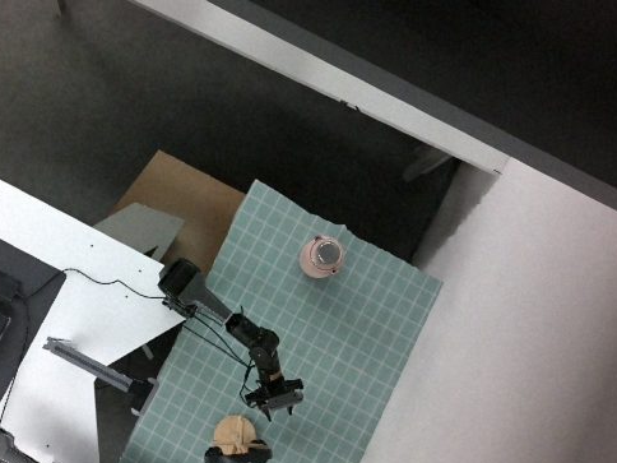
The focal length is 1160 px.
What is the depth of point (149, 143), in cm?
405.3
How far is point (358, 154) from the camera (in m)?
4.046
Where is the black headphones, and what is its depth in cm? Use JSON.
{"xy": [258, 455], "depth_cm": 293.7}
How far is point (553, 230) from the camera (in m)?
2.441
